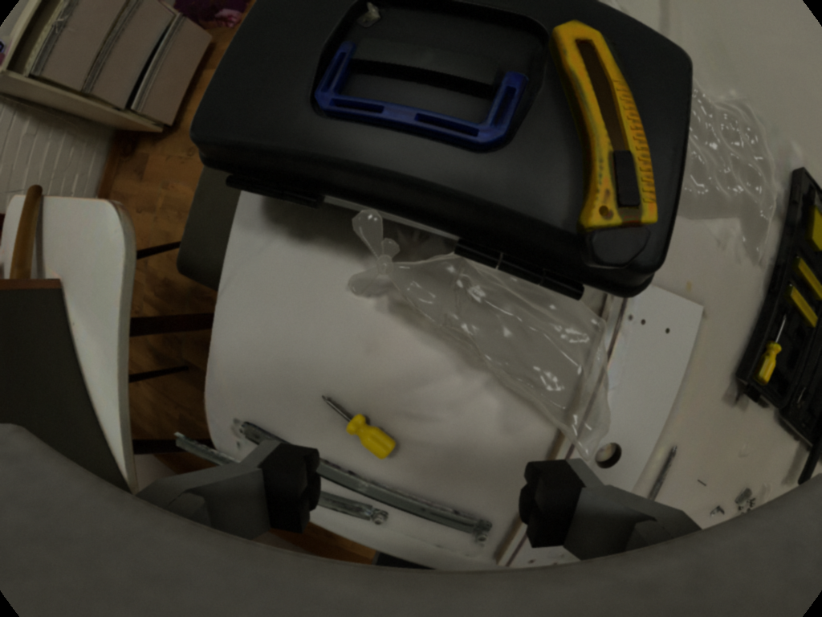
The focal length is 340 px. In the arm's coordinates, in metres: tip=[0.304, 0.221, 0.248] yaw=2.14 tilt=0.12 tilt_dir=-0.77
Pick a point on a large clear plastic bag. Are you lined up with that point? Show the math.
Large clear plastic bag: at (496, 320)
Where the gripper would land: (454, 337)
Error right in the picture ~ 0.029 m
Error up in the picture ~ 0.025 m
Picture right, in the arm's axes = (cos(yaw), sin(yaw)) = (cos(2.14), sin(2.14)) = (-0.539, 0.842)
Picture up, in the arm's axes = (-sin(yaw), cos(yaw)) = (-0.842, -0.539)
Move = error right * picture right + error up * picture up = 0.029 * (-0.539, 0.842) + 0.025 * (-0.842, -0.539) = (-0.037, 0.011) m
Target = tip + move = (0.304, 0.221) + (-0.037, 0.011) = (0.267, 0.232) m
Length of the move = sqrt((-0.037)**2 + 0.011**2) = 0.039 m
Lined up (within 0.02 m)? 0.039 >= 0.02, so no
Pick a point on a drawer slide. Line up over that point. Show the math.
Drawer slide: at (441, 512)
Where the gripper would land: (454, 337)
Error right in the picture ~ 0.004 m
Error up in the picture ~ -0.191 m
Picture right, in the arm's axes = (cos(yaw), sin(yaw)) = (cos(2.14), sin(2.14)) = (-0.539, 0.842)
Picture up, in the arm's axes = (-sin(yaw), cos(yaw)) = (-0.842, -0.539)
Move = error right * picture right + error up * picture up = 0.004 * (-0.539, 0.842) + (-0.191) * (-0.842, -0.539) = (0.159, 0.106) m
Target = tip + move = (0.304, 0.221) + (0.159, 0.106) = (0.463, 0.327) m
Length of the move = sqrt(0.159**2 + 0.106**2) = 0.191 m
Lined up already (within 0.02 m)? 0.191 >= 0.02, so no
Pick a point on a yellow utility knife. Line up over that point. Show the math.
Yellow utility knife: at (628, 197)
Where the gripper would land: (454, 337)
Error right in the picture ~ 0.084 m
Error up in the picture ~ 0.098 m
Picture right, in the arm's axes = (cos(yaw), sin(yaw)) = (cos(2.14), sin(2.14)) = (-0.539, 0.842)
Picture up, in the arm's axes = (-sin(yaw), cos(yaw)) = (-0.842, -0.539)
Move = error right * picture right + error up * picture up = 0.084 * (-0.539, 0.842) + 0.098 * (-0.842, -0.539) = (-0.128, 0.018) m
Target = tip + move = (0.304, 0.221) + (-0.128, 0.018) = (0.176, 0.239) m
Length of the move = sqrt((-0.128)**2 + 0.018**2) = 0.129 m
Lined up already (within 0.02 m)? 0.129 >= 0.02, so no
